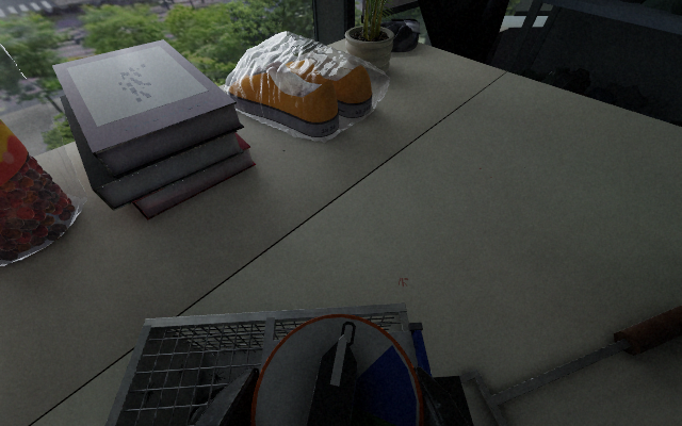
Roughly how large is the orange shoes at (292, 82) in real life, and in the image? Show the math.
Real size: about 26.7 cm
Endpoints: (239, 59), (368, 115)
Size in pixels = sqrt((368 - 239)^2 + (115 - 59)^2) = 141 px
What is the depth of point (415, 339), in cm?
16.9
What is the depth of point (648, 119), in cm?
50.1
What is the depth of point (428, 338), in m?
0.27
